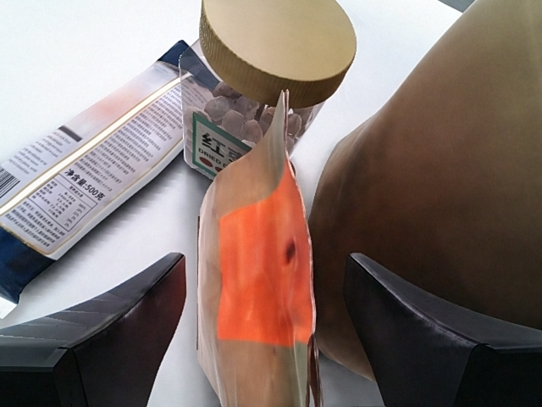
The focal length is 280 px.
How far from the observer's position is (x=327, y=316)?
204 mm

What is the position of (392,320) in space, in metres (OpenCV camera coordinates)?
(0.036, 0.035, 0.083)

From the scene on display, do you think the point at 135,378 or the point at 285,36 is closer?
the point at 135,378

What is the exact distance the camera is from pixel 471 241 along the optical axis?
0.099 metres

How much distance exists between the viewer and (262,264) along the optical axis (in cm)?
12.8

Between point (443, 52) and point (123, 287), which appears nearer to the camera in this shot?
point (123, 287)

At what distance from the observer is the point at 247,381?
0.115m

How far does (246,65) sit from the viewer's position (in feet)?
0.463

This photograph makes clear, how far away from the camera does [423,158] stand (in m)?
0.124

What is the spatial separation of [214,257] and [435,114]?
0.424ft

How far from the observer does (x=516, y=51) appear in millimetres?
100

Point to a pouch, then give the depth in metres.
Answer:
[259, 262], 0.129 metres

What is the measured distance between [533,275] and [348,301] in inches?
2.36

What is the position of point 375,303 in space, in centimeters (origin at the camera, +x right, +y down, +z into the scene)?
(3.5, 3.4, 9.3)

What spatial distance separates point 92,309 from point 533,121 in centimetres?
13.7

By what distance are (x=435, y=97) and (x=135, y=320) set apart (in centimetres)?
14.7

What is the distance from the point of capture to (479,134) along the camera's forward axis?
10.1 cm

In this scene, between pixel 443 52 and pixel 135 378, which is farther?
pixel 443 52
